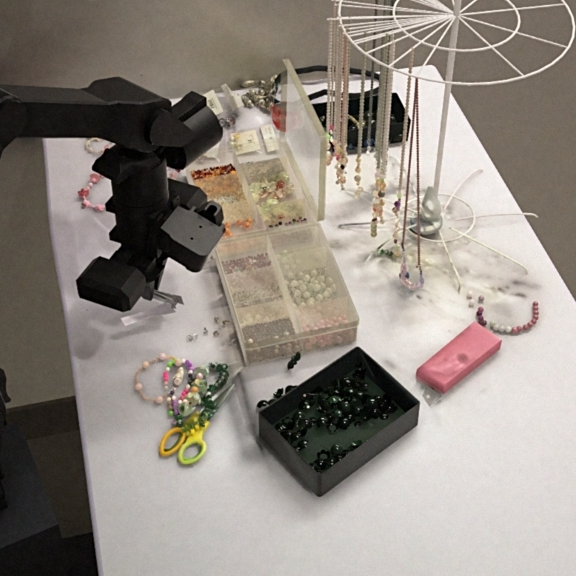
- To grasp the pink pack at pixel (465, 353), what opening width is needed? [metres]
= 0.04
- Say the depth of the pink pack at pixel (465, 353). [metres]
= 1.20
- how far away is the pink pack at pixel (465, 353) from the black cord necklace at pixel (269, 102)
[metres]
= 0.53
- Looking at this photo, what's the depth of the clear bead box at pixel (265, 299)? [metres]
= 1.22
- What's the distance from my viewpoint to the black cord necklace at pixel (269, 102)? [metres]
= 1.54
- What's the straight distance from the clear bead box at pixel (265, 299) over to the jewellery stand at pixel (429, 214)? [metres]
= 0.26
